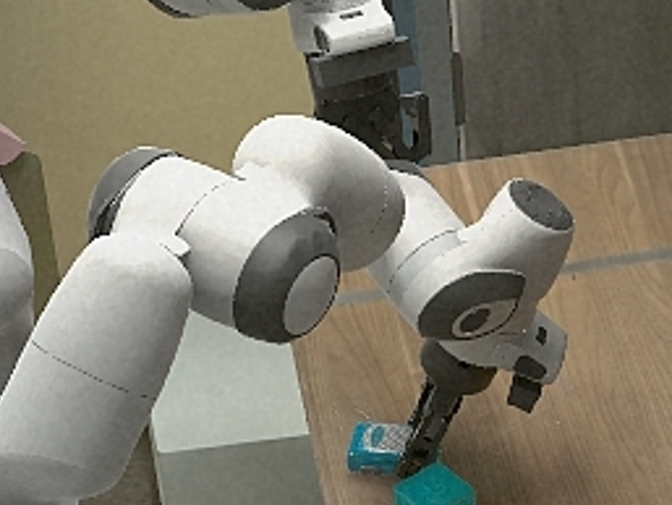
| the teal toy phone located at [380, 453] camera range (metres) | 3.10 |
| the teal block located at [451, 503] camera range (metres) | 3.00 |
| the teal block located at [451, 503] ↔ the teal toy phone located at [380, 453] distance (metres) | 0.13 |
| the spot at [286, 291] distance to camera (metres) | 2.48 |
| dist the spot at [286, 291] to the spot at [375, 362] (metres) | 0.78 |
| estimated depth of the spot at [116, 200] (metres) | 2.54 |
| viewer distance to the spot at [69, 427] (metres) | 2.45 |
